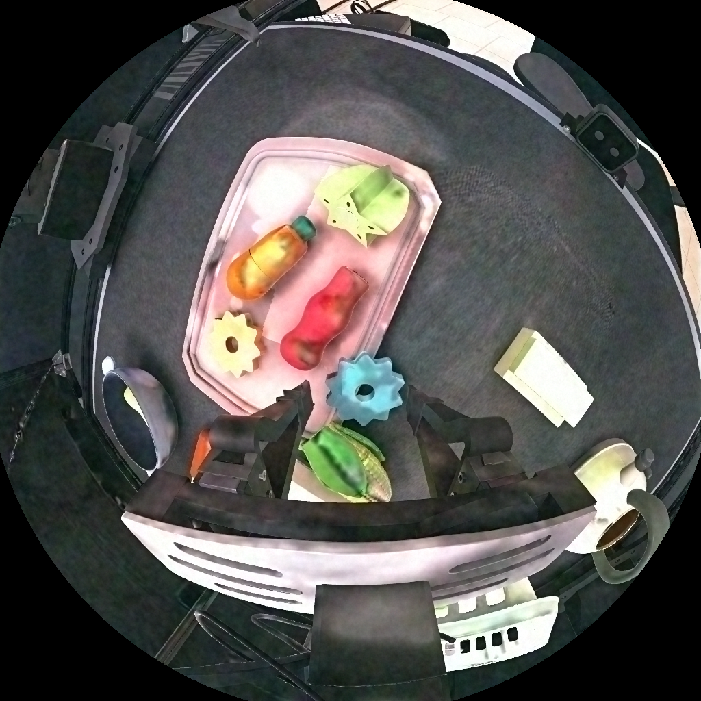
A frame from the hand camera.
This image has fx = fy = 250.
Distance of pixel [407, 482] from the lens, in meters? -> Maybe 0.187 m.
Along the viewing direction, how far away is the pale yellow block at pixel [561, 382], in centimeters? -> Its depth is about 11.6 cm.
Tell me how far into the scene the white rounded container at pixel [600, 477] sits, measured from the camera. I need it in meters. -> The depth is 0.115 m.
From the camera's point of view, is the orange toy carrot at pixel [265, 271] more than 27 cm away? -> Nope
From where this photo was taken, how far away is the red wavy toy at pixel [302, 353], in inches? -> 5.9 in.
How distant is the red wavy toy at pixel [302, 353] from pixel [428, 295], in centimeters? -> Best guess: 8.8 cm.
